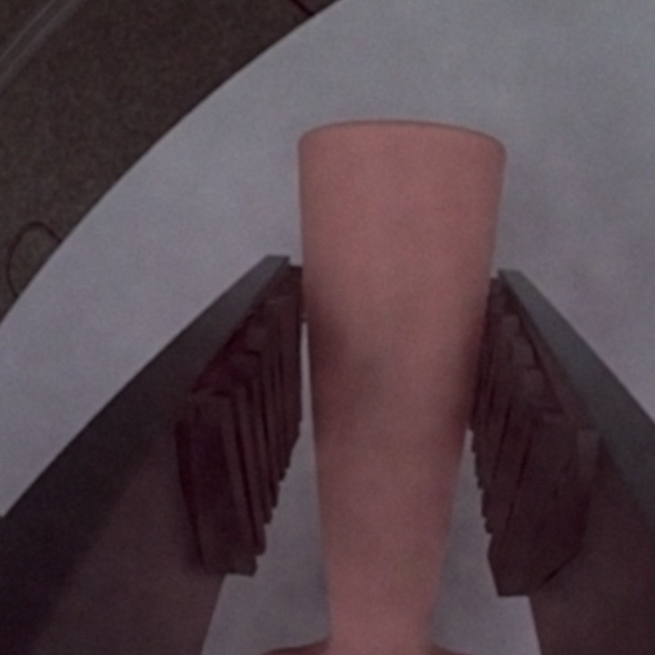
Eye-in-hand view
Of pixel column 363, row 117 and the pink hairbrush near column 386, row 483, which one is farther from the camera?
Pixel column 363, row 117.

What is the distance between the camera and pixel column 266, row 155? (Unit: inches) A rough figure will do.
I'd estimate 5 inches.

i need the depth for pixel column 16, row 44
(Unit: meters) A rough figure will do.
Maybe 0.69 meters.

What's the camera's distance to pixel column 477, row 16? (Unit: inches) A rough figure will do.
About 4 inches from the camera.

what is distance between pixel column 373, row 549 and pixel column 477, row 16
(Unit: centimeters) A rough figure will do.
It's about 13 centimeters.

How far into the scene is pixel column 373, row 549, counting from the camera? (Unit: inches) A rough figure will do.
Around 3 inches.

